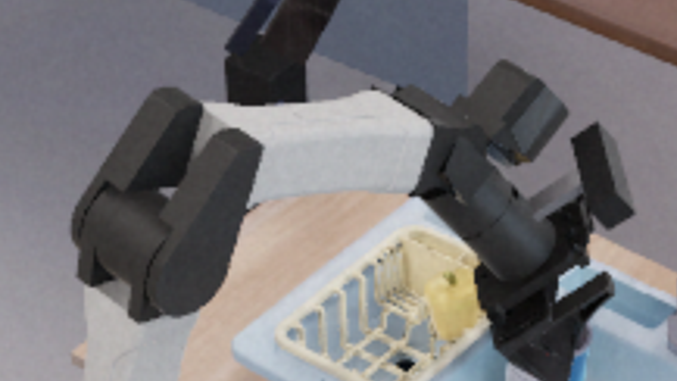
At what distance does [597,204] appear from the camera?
1.873m

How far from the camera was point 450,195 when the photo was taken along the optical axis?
1.877 metres

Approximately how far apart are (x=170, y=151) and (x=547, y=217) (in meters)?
0.381

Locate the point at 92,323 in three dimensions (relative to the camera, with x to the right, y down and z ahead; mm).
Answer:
(-163, 88, 1714)

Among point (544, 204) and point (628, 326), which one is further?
point (628, 326)

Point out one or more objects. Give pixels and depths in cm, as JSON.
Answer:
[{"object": "yellow dish rack", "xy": [413, 254], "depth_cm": 212.8}]

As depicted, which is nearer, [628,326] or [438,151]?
[438,151]

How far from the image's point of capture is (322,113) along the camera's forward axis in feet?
5.749

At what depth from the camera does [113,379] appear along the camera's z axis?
5.623 ft

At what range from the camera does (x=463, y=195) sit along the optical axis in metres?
1.845

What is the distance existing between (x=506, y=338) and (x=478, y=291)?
0.177 feet

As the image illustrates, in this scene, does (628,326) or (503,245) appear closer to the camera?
(503,245)

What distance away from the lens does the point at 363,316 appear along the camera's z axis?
83.19 inches

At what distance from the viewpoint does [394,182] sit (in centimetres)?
179.7

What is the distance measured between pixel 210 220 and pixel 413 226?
1.658ft

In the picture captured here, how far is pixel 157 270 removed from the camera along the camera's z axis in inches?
64.81

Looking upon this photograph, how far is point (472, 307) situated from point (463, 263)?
0.068 metres

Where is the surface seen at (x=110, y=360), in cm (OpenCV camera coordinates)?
(-15.0, 11.2, 170.8)
